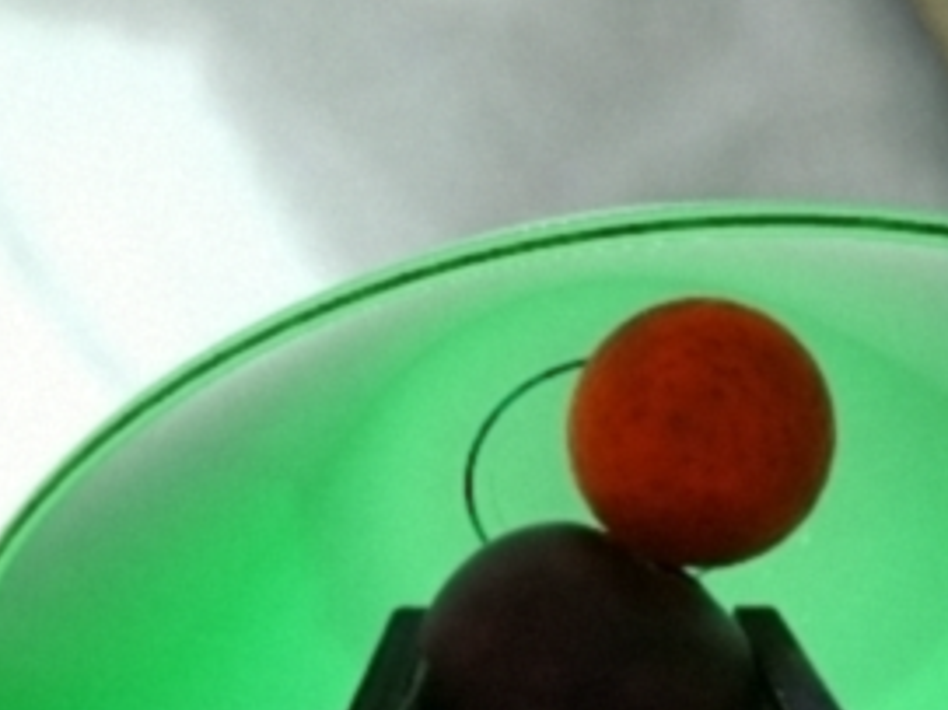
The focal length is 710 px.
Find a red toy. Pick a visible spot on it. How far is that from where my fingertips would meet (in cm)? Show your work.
Where the fingertips would meet: at (579, 654), depth ≈ 11.7 cm
Red toy: at (680, 403), depth ≈ 9.3 cm
Ahead = object depth - fingertip depth = 9.3 - 11.7 = -2.4 cm
Right of the fingertips ≈ 1.2 cm
Down from the fingertips ≈ -4.2 cm
Distance = sqrt(ahead^2 + right^2 + down^2) = sqrt((-2.4)^2 + 1.2^2 + (-4.2)^2) = 5.0 cm
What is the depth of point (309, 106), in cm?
11.8
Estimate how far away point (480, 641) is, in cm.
9.0
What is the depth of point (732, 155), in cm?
12.2
